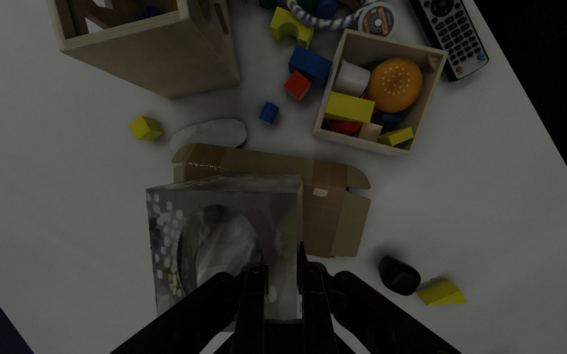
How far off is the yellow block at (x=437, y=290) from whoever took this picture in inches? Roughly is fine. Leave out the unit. 12
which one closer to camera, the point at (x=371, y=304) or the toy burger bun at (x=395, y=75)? point at (x=371, y=304)
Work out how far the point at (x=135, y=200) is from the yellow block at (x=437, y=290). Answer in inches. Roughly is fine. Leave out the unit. 23
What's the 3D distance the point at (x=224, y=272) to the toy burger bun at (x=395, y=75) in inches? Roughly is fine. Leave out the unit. 12
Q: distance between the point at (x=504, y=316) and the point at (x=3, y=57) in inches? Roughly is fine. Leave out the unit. 41
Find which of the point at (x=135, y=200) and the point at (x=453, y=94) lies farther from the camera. point at (x=135, y=200)
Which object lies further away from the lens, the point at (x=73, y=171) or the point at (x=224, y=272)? point at (x=73, y=171)
